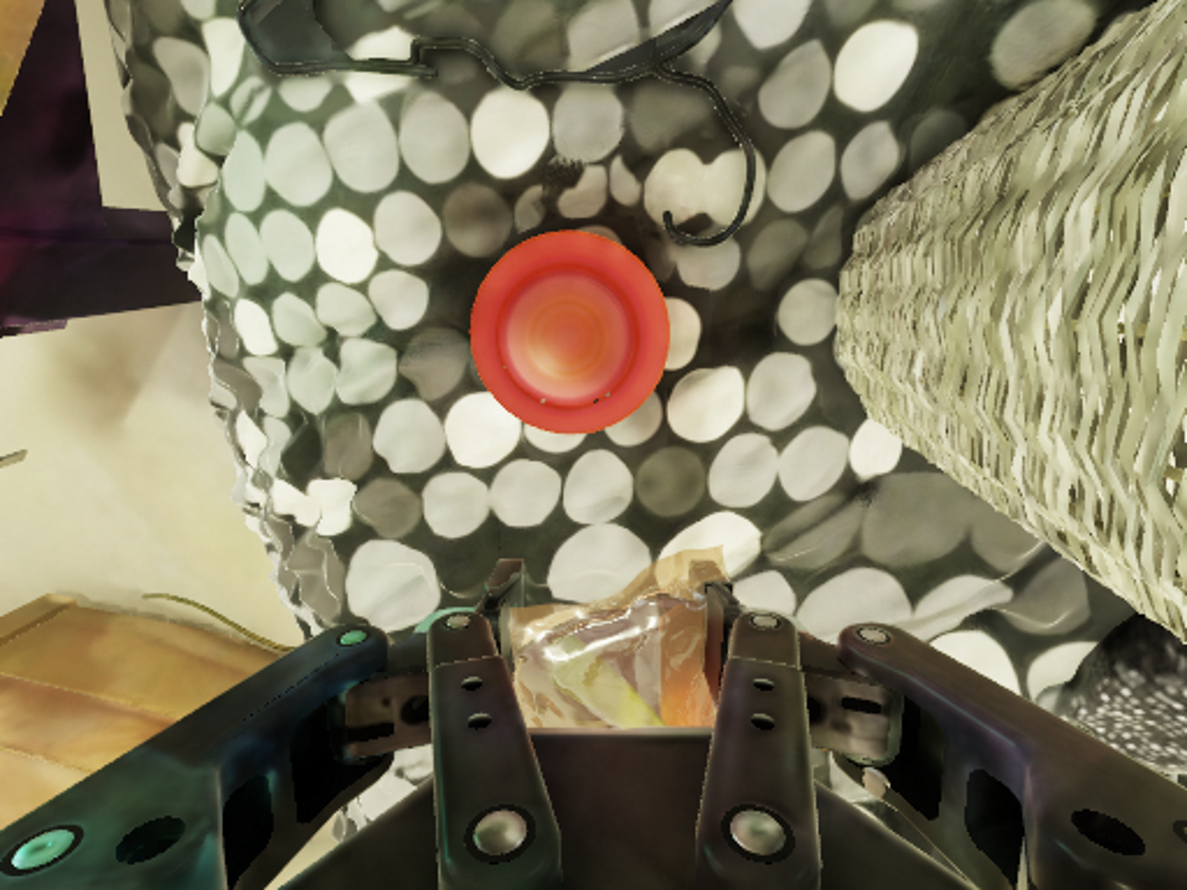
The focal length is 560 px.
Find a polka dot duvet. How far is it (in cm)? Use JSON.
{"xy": [353, 418], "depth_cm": 40.6}
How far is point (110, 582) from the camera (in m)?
1.39
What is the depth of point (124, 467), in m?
1.29
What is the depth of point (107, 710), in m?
1.12
